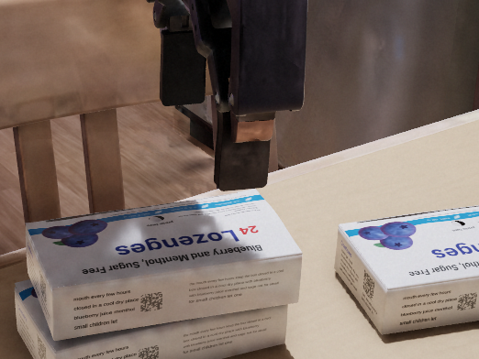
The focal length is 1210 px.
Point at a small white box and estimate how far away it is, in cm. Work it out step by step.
Position in the image: (111, 274)
Endpoints: (32, 283), (296, 243)
Size in pixels = sqrt((296 - 32)^2 + (283 - 243)^2) = 267 px
Physical size: about 12.6 cm
Depth = focal length * physical size / size in pixels = 1210 * 12.6 / 267 = 57.1 cm
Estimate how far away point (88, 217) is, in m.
0.60
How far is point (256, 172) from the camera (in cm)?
51.2
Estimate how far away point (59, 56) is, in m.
0.76
